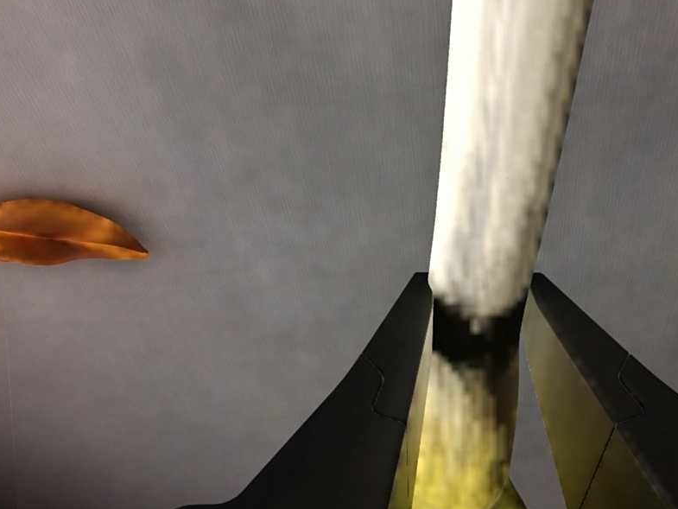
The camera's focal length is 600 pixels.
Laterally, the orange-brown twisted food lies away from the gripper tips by 5.8 inches to the left.
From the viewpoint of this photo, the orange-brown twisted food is 8.4 inches away.
